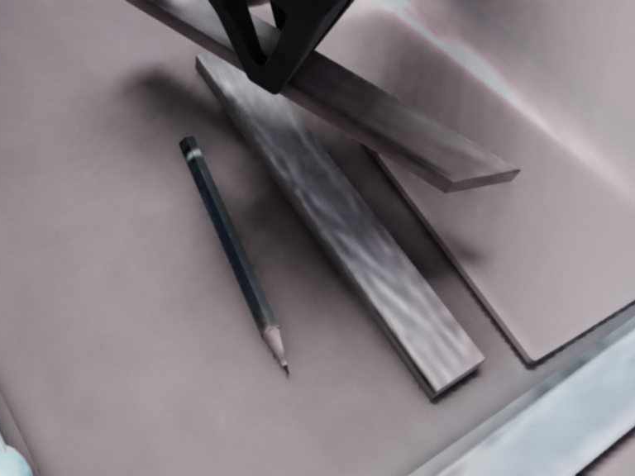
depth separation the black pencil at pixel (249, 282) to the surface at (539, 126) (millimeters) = 71
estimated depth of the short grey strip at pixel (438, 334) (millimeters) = 252
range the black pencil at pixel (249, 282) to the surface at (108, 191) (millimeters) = 78
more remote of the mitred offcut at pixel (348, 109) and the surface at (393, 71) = surface at (393, 71)
